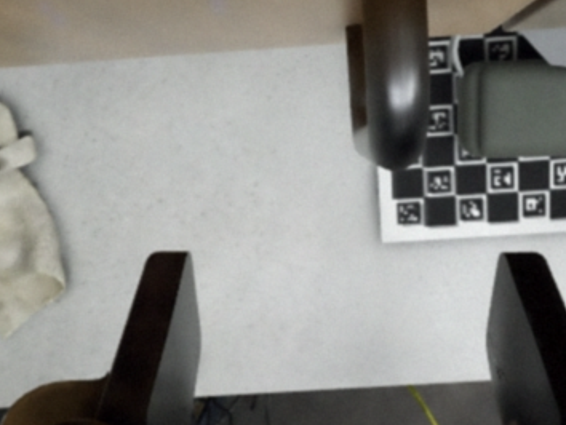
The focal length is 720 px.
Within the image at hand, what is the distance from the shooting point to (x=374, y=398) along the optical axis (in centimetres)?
162.5

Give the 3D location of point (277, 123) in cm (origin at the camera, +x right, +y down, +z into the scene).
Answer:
(-0.5, -8.8, 71.9)

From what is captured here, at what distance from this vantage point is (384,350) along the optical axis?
73.4 centimetres

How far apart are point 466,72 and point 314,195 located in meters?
0.192

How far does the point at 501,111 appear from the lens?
61.0 centimetres

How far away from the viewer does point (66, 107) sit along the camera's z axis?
734 millimetres

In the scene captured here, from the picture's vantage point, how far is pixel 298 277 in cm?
73.3

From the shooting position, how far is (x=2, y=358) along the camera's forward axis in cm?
76.5

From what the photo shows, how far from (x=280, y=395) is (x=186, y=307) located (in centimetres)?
158.1

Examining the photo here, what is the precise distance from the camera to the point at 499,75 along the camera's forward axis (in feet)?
1.987

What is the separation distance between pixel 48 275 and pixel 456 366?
429 mm

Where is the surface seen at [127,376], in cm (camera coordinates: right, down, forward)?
(-2.0, 2.1, 9.2)

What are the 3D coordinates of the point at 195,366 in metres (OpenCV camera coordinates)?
(-0.015, 0.026, 0.121)

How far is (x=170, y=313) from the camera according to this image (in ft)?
0.335

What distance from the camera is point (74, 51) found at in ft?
0.669

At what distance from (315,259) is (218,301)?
0.110m
